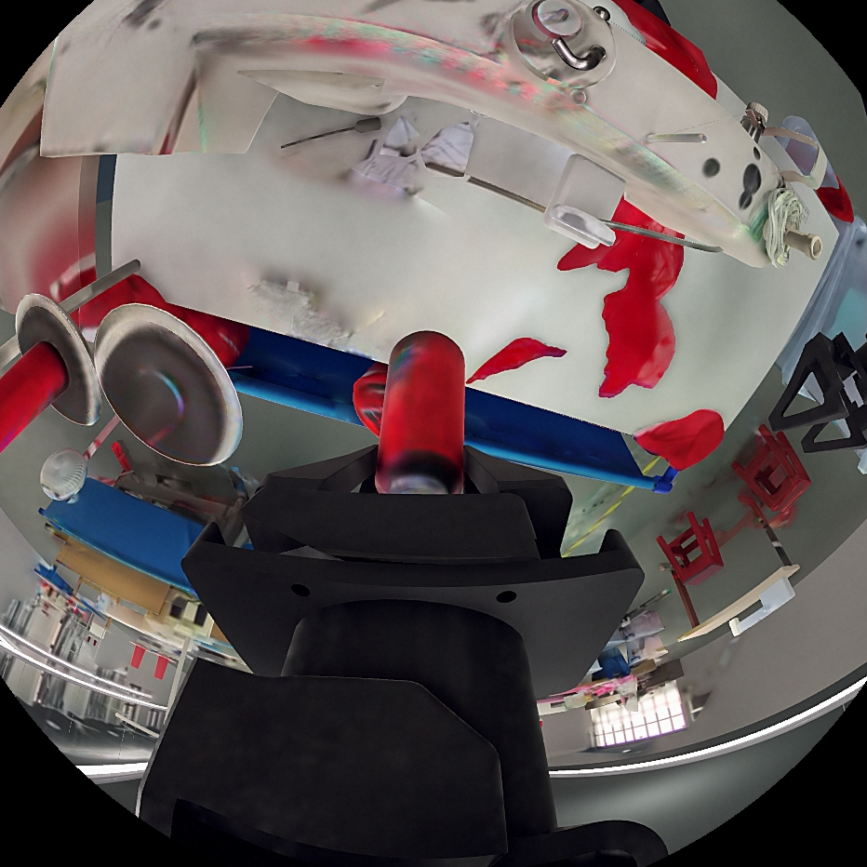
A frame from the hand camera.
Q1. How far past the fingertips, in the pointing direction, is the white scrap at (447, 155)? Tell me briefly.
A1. 23.1 centimetres.

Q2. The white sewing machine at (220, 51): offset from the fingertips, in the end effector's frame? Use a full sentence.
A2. Go 11.1 centimetres to the left, 22.4 centimetres up and 2.0 centimetres forward.

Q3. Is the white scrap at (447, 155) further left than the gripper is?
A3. No

